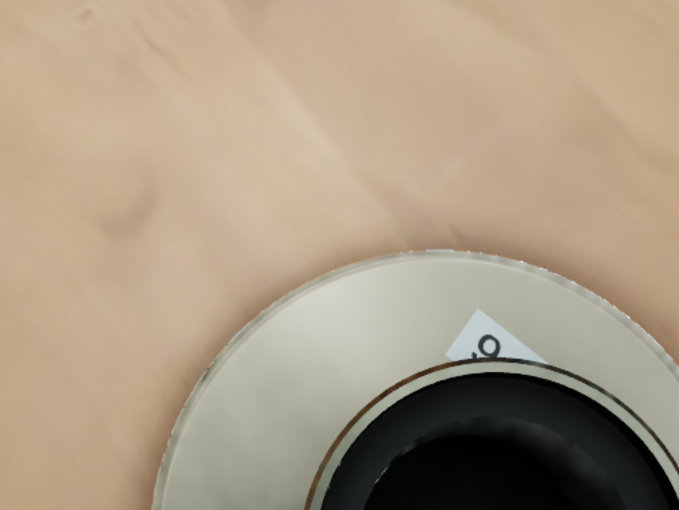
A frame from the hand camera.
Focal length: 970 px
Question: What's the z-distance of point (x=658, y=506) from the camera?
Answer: 97 millimetres, roughly.

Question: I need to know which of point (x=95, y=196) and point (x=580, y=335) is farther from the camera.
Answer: Probably point (x=95, y=196).

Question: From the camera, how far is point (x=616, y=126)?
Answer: Looks like 190 millimetres.

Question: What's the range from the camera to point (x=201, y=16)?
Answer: About 198 millimetres from the camera.

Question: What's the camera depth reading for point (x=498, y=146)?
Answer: It's 189 millimetres away.

